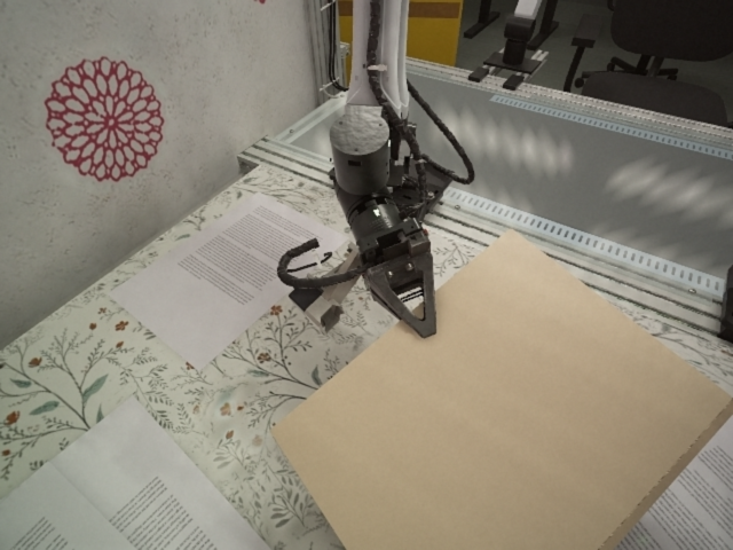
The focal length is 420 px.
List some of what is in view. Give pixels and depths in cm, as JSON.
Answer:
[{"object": "beige folder", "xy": [561, 453], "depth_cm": 33.8}, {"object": "white printed paper", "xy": [219, 306], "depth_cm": 58.7}]

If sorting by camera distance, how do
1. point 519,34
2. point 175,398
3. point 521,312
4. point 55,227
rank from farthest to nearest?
point 519,34 > point 55,227 > point 175,398 > point 521,312

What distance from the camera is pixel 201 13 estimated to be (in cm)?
66.6

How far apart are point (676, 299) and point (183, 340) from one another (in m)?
0.67

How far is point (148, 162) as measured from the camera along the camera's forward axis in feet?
2.26

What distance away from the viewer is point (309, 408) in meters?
0.38

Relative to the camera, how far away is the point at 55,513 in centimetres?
41.5

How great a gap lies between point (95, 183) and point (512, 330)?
619 millimetres

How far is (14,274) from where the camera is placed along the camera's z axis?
0.58 metres

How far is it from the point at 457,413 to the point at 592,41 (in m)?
1.52

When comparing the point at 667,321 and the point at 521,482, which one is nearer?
the point at 521,482

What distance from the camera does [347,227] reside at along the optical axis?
0.69 meters

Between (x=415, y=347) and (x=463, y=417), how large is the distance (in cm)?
7.4

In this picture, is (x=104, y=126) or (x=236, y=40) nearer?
(x=104, y=126)

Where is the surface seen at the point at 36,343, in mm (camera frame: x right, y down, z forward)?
(-435, 90, 554)

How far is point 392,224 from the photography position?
0.43m

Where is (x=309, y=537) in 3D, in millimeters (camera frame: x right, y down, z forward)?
(-54, 249, 400)

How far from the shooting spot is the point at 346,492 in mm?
347
